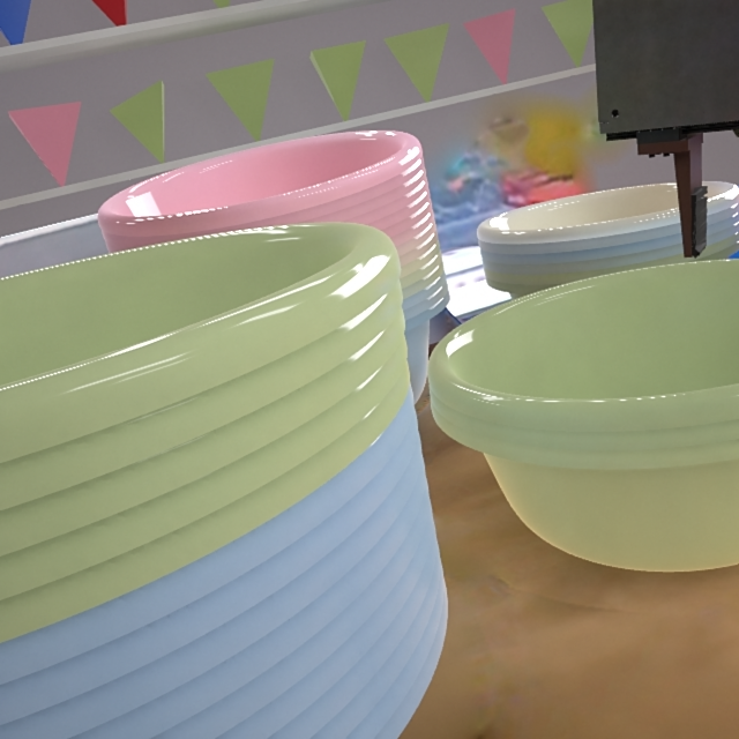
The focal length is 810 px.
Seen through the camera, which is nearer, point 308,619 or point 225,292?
point 308,619

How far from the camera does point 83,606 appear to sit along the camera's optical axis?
21.5cm

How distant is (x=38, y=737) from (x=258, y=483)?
90 millimetres

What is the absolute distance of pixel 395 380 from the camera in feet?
1.015

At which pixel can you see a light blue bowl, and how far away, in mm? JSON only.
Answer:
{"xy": [45, 682], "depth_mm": 217}

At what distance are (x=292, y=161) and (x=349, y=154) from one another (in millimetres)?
84

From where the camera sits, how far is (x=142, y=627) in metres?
0.227

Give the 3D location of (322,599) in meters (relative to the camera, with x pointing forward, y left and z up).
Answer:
(0.269, 0.016, -0.077)

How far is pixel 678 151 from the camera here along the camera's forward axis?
0.443 metres

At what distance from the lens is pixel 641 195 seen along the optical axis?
1151 millimetres

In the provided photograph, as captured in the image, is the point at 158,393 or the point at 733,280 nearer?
the point at 158,393

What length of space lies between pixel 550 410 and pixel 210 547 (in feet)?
0.990

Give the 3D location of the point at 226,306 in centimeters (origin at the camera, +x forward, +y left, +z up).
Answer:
(47.8, 8.5, 3.7)

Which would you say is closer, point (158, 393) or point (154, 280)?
point (158, 393)

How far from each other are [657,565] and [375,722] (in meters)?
0.312

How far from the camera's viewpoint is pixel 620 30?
43.6cm

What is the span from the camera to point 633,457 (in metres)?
0.469

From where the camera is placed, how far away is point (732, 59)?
41.1cm
